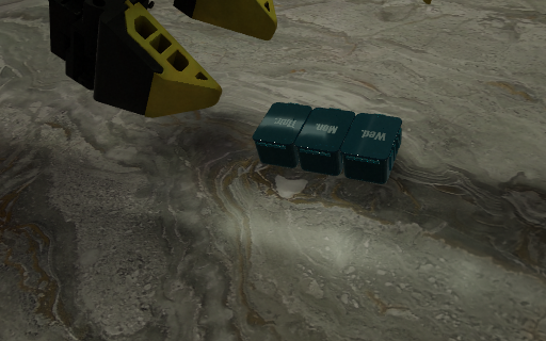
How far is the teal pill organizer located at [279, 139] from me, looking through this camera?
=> 30.0 cm
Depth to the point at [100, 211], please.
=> 31.7 cm
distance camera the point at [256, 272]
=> 26.3 cm
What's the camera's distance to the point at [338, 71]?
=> 38.3 cm
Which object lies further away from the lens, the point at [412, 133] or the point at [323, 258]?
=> The point at [412, 133]
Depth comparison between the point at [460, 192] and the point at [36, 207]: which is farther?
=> The point at [36, 207]
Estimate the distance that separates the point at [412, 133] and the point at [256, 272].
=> 13.9 cm
